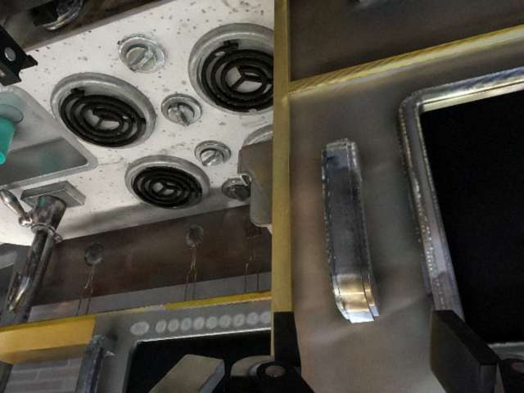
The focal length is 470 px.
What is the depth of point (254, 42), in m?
0.53
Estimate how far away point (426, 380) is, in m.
0.22
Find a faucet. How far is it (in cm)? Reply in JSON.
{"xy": [15, 295], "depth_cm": 69.4}
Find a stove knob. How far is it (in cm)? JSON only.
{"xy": [234, 190], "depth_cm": 74.5}
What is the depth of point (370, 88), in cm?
32.7
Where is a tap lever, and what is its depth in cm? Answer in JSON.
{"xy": [5, 196], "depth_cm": 74.9}
